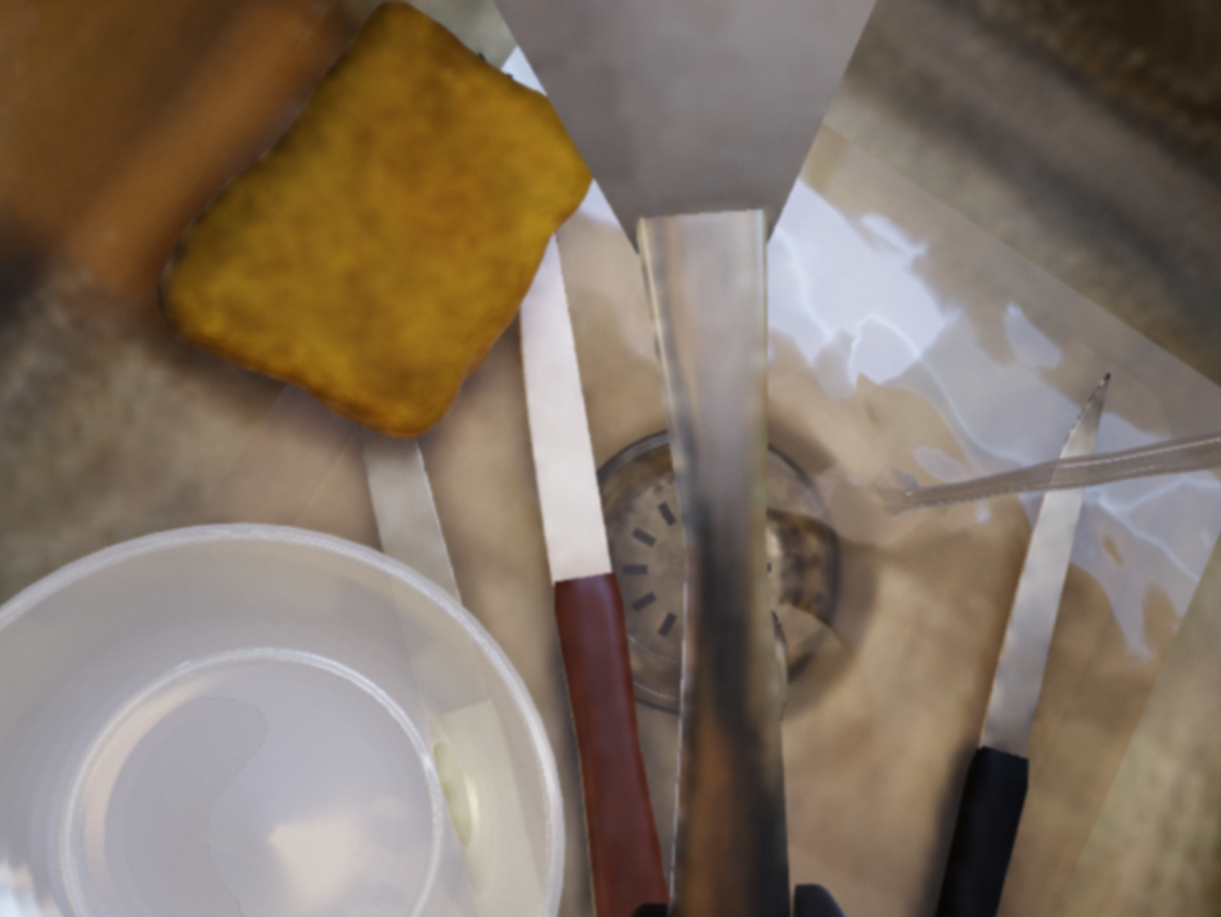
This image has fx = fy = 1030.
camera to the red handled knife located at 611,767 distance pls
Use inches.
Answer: roughly 9.1 in
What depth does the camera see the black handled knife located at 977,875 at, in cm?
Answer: roughly 25.0 cm
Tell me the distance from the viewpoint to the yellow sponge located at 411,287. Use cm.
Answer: roughly 21.4 cm
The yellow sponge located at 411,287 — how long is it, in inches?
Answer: roughly 3.2 in
